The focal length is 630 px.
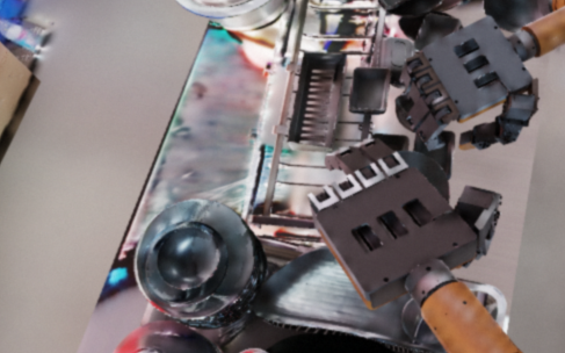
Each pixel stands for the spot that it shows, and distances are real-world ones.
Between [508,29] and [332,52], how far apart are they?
33.3cm

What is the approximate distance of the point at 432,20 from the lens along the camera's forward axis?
3.959 ft

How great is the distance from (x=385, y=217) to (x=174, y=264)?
0.45m

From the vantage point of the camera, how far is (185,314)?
0.95 meters

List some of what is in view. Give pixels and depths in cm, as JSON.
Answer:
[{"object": "slotted rectangular holder", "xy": [305, 134], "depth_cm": 119.8}]

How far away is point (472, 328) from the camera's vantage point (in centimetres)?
54.4

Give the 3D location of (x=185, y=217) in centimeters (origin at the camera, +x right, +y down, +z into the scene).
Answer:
(-16.1, 6.8, 103.1)

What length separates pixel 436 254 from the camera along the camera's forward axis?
61.2 centimetres

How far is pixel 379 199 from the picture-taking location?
2.215 ft

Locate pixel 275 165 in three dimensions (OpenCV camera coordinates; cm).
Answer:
(-1.3, -2.0, 115.2)

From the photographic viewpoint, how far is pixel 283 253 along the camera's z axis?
110.0 cm

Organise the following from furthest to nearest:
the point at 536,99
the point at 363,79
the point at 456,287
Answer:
the point at 363,79 > the point at 536,99 > the point at 456,287

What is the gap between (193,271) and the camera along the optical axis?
100.1cm

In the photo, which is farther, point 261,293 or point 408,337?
point 261,293

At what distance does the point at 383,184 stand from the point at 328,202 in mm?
63

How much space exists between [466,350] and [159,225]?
603 millimetres

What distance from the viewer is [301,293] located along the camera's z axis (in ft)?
3.29

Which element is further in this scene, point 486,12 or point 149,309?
point 486,12
